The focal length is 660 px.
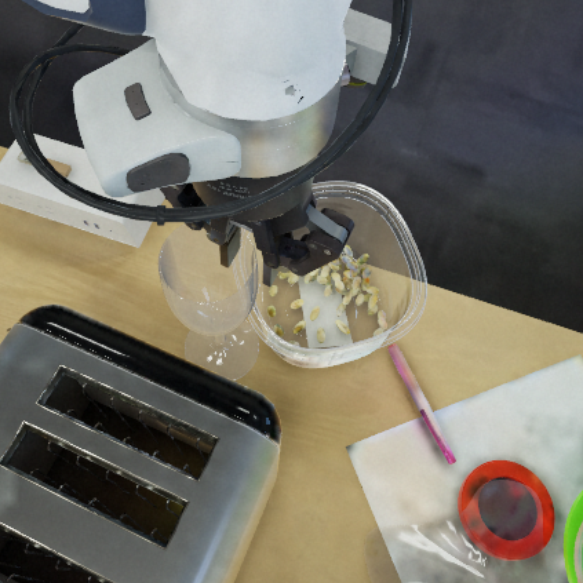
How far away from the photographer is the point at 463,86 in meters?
1.857

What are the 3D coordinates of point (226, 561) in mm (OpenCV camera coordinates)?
(-45, 186, 474)

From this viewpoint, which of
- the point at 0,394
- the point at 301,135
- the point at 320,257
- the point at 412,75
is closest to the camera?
the point at 301,135

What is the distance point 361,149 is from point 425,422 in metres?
1.181

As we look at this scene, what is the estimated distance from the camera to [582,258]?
5.355ft

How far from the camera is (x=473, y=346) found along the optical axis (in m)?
0.726

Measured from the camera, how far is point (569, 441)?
0.686 m

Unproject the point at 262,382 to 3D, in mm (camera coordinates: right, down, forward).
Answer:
(-30, 94, 700)

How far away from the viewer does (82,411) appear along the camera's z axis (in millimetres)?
599

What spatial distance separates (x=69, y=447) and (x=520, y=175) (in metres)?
1.521

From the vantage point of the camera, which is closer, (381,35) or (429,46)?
(381,35)

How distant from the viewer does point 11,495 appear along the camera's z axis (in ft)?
1.527

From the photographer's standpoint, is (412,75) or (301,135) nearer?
(301,135)

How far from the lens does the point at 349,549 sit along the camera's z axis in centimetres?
63.7

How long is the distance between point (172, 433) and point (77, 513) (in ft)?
0.426

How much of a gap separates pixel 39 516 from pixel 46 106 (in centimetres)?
155.4

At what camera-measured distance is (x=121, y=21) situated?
0.833ft

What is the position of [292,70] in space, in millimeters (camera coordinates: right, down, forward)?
(1, -91, 263)

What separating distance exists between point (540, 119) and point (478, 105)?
0.573 ft

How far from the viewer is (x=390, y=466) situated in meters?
0.668

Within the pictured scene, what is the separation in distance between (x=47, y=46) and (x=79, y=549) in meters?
1.766

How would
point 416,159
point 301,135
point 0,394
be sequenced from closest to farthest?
point 301,135 < point 0,394 < point 416,159

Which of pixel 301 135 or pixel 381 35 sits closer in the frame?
pixel 301 135
